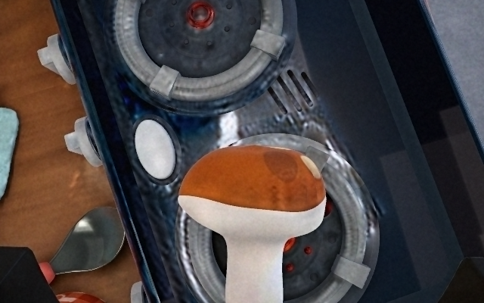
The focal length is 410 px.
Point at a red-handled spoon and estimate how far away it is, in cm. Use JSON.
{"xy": [85, 252], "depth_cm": 24.3}
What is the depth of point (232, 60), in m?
0.197
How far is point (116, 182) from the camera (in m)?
0.194
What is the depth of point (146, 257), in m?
0.190
